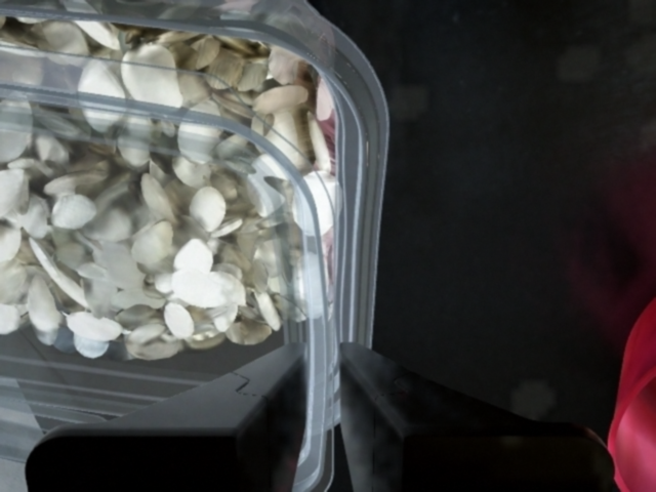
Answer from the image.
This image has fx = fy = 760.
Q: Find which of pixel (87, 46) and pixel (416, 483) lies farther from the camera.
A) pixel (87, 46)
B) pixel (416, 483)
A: A
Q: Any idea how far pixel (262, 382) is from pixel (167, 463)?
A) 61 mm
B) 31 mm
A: B
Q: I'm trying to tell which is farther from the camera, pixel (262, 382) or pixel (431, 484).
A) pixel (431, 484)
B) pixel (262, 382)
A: B
